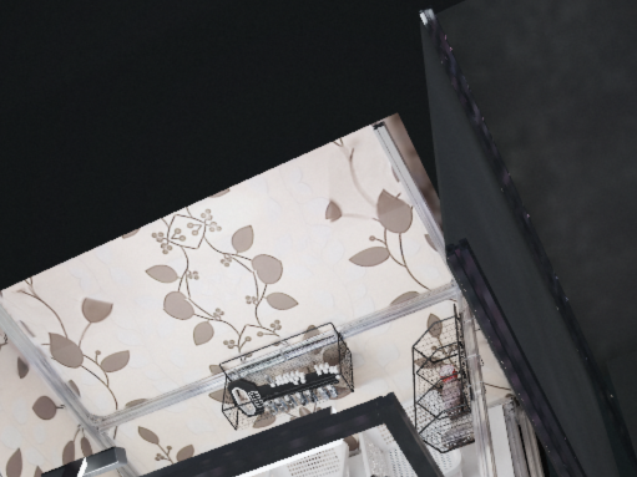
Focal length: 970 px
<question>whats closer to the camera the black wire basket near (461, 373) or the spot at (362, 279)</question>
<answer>The black wire basket near (461, 373).</answer>
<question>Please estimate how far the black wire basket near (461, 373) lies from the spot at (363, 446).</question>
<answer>0.63 m.</answer>
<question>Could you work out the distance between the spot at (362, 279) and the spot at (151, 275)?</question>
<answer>0.57 m.</answer>
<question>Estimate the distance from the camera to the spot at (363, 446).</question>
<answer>2.72 m.</answer>
